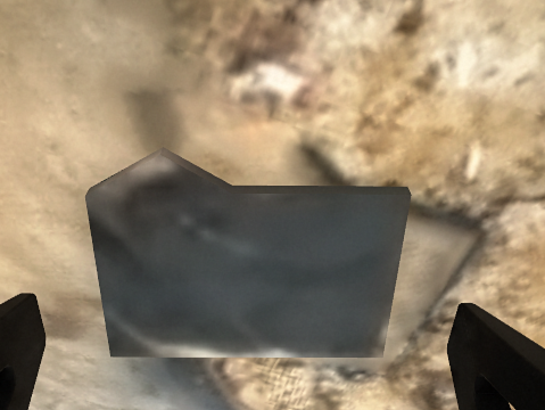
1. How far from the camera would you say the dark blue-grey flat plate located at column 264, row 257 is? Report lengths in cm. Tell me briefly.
Looks like 12.4cm.
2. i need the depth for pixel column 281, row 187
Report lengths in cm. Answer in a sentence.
I'd say 11.8cm.
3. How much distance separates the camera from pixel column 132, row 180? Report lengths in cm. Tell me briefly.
About 11.3cm from the camera.
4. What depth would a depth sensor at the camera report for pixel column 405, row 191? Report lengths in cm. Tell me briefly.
Close to 11.7cm.
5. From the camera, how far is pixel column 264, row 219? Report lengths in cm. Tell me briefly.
11.9cm.
